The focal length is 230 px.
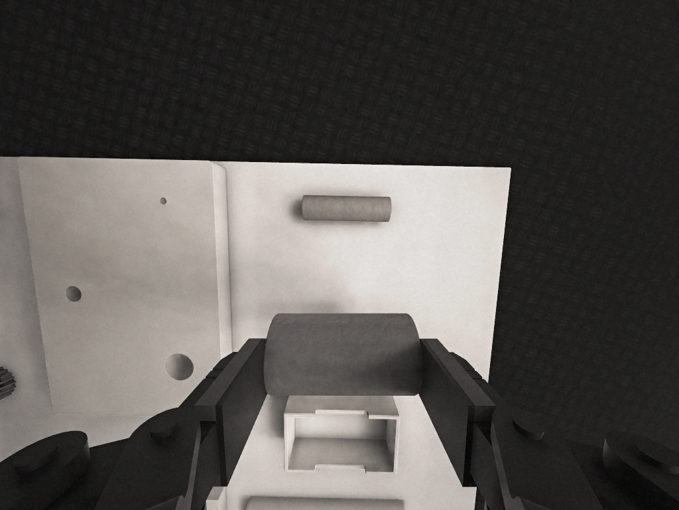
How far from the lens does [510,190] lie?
144 mm

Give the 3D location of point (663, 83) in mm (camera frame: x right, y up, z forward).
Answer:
(189, 100, 136)

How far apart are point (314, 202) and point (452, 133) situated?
93 mm

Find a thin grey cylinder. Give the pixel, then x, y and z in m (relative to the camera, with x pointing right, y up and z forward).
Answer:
(346, 210), at (0.004, 0.024, 0.126)

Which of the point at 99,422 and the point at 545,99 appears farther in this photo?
the point at 99,422

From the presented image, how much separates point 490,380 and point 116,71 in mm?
303

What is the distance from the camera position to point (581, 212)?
0.145 metres

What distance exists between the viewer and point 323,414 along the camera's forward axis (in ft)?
0.513

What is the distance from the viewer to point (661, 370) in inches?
6.22

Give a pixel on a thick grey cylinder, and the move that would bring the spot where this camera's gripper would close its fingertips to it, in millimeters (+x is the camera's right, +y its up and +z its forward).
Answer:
[297,349], offset (-17, 7, -4)

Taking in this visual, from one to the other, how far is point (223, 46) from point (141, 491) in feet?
0.620

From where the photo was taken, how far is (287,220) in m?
0.141

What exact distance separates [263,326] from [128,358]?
7.8 cm

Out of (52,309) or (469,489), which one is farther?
(469,489)

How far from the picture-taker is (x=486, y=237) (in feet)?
0.464

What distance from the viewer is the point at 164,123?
14.0 cm

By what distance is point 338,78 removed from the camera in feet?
0.448

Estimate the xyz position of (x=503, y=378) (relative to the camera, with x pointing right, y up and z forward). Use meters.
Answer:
(0.112, -0.084, 0.159)
